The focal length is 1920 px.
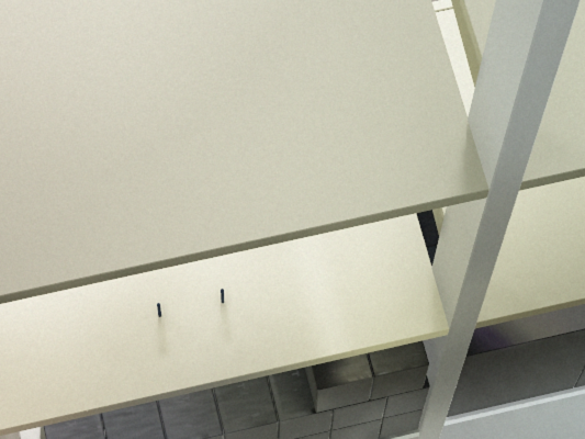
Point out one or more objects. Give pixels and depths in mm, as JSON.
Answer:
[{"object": "dark grey box", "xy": [363, 413], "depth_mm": 2581}]

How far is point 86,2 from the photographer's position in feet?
6.59

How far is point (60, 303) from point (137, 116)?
1.437 ft

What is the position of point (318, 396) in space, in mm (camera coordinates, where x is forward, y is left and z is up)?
(2463, -34, -227)

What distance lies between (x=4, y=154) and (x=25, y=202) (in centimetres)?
5.8

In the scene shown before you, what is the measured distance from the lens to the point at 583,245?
236.9 cm

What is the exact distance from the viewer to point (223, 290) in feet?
7.52

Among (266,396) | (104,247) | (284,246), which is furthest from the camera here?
(266,396)

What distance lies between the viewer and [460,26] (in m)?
2.07

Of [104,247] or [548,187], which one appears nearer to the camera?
[104,247]

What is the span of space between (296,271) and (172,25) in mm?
456

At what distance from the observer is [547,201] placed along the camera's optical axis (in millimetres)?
2391

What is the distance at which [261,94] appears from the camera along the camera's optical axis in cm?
197.2

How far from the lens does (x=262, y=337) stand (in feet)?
7.59

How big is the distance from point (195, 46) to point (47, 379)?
51.1 cm

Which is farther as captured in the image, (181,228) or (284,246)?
(284,246)

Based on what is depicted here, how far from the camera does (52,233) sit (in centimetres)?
190.8

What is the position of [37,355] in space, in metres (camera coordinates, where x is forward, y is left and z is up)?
(2.300, 0.305, -0.162)
